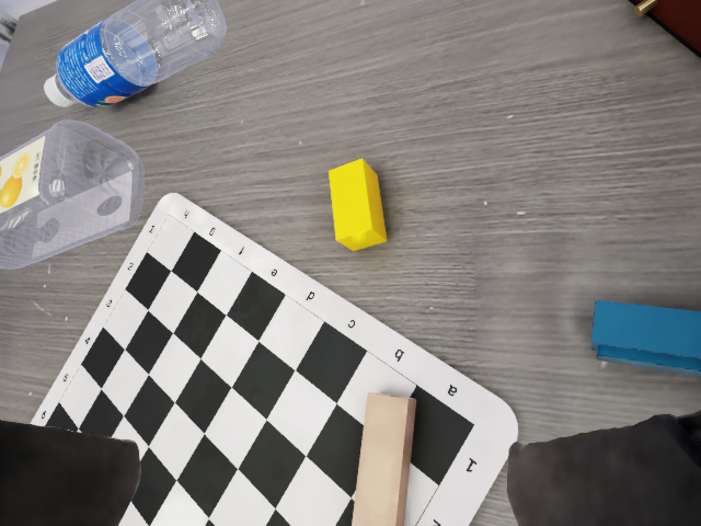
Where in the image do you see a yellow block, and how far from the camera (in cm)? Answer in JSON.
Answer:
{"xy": [359, 196], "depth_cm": 29.0}

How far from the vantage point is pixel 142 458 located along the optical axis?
340mm

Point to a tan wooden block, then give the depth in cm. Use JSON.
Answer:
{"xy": [374, 493], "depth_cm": 24.6}

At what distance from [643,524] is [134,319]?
15.31 inches

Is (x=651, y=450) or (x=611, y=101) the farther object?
(x=611, y=101)

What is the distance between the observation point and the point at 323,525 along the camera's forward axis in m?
0.268

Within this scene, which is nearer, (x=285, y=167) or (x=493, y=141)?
(x=493, y=141)

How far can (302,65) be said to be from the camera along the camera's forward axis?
0.380m

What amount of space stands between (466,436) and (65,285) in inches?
15.34

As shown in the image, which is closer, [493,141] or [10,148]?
[493,141]

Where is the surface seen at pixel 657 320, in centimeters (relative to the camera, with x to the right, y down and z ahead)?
(13.0, 2.4, 19.8)

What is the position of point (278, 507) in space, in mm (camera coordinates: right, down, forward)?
(-43, 148, 283)

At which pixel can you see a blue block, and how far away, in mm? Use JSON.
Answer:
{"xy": [656, 336], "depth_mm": 196}

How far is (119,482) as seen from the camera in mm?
102

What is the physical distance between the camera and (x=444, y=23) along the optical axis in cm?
32.8

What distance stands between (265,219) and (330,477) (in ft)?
0.604

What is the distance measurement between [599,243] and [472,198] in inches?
2.92

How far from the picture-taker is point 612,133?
0.845 feet

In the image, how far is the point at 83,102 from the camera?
456 millimetres

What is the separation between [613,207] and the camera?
247 mm

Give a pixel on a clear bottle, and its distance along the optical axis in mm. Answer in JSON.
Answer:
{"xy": [81, 77], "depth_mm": 430}
